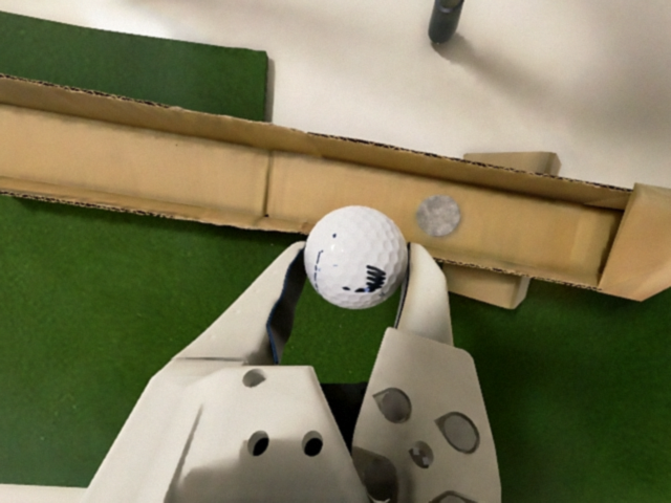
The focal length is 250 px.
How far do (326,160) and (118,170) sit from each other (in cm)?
15.2

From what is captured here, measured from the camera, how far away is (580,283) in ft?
0.464

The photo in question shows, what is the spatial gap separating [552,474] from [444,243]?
0.913 feet

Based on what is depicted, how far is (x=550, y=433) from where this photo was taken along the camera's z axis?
239mm

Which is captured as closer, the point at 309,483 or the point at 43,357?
the point at 309,483

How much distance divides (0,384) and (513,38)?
1.626ft

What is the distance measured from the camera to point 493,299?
18.1 centimetres

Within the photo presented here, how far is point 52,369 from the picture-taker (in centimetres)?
20.9

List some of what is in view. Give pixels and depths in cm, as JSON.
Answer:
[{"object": "white golf ball", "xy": [342, 269], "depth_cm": 8.5}]

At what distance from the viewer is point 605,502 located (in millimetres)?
242

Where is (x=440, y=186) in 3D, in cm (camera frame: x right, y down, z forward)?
(7.1, -4.4, 16.8)

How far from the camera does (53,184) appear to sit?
18.0 centimetres

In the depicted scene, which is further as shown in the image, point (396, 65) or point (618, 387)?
point (618, 387)

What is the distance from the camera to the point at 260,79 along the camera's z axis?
17.7cm

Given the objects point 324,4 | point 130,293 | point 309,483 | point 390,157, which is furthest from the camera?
point 130,293

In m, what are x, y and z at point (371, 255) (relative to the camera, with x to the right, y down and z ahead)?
(0.012, 0.001, 0.085)

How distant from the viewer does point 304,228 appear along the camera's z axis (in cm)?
17.0

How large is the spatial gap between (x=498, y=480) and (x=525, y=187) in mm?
166
